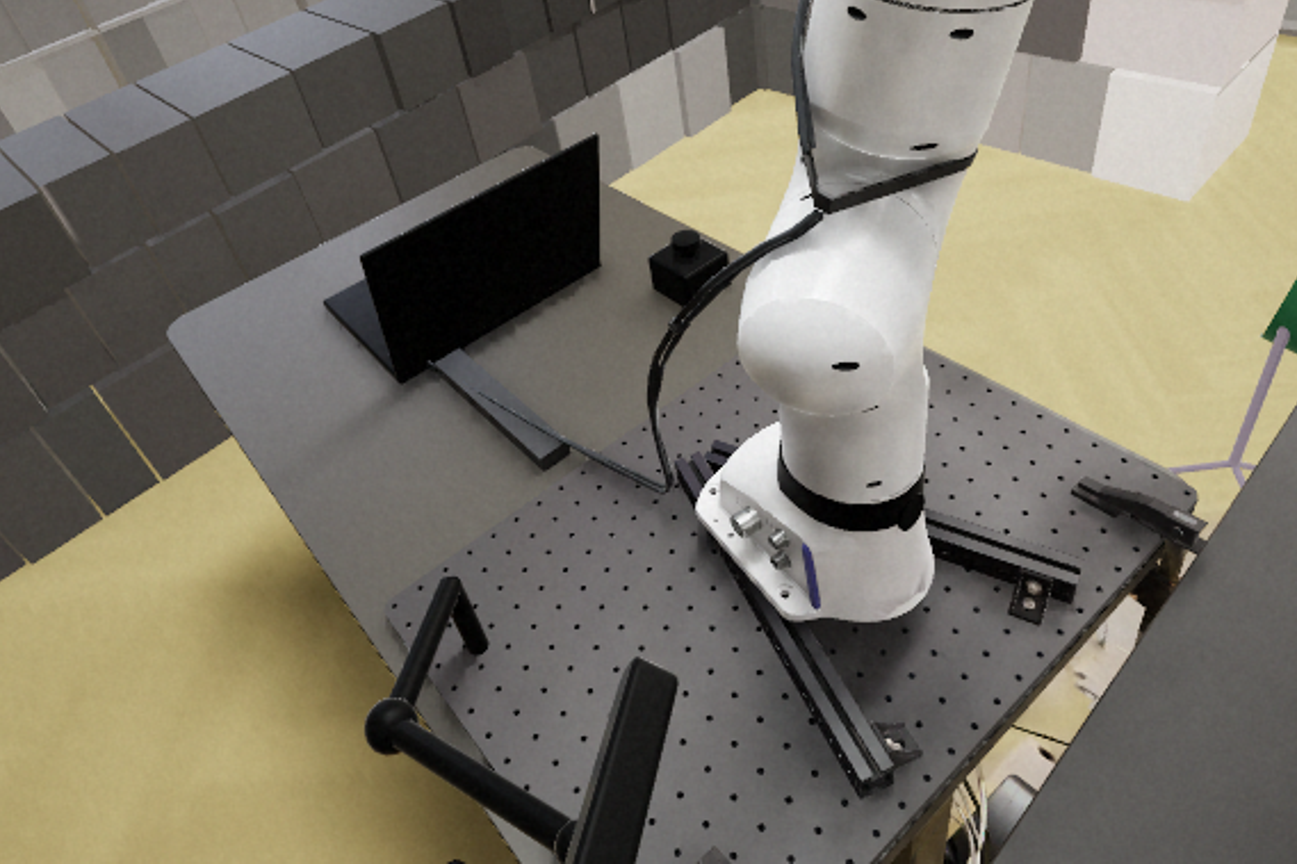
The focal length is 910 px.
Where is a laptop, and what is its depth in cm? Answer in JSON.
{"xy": [447, 267], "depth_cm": 111.5}
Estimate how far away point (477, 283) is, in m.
1.172
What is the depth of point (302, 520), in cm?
103.9
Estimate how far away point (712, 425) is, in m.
1.033
